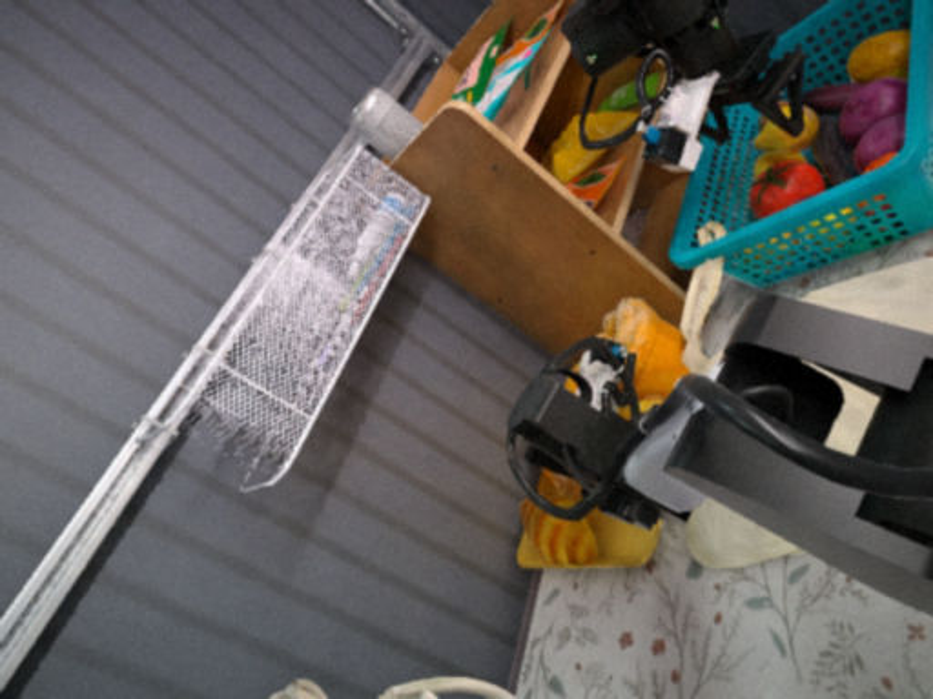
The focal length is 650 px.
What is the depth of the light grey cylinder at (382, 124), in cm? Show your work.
Real size ~ 5.7 cm
Edges: (368, 142), (400, 103)
Size in pixels = sqrt((400 - 368)**2 + (142 - 103)**2) = 50 px
Distance = focal length * real size / size in pixels = 650 * 5.7 / 50 = 74.1 cm
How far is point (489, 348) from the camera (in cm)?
91.4
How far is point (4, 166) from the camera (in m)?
0.613
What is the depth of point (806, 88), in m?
0.826
